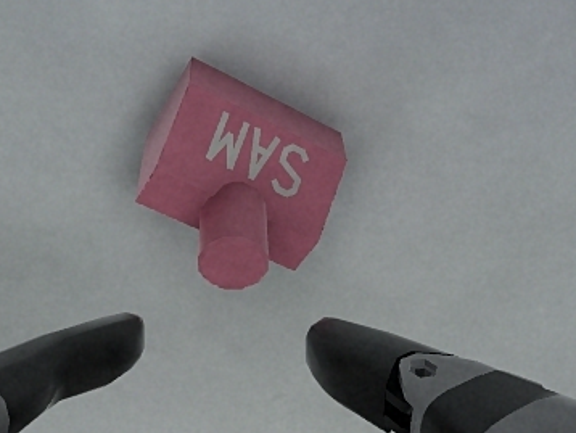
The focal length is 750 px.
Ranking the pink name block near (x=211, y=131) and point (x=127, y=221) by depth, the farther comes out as point (x=127, y=221).
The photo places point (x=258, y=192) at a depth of 16 centimeters.
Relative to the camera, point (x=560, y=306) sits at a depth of 22 centimeters.
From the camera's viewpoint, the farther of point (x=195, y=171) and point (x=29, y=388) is point (x=195, y=171).
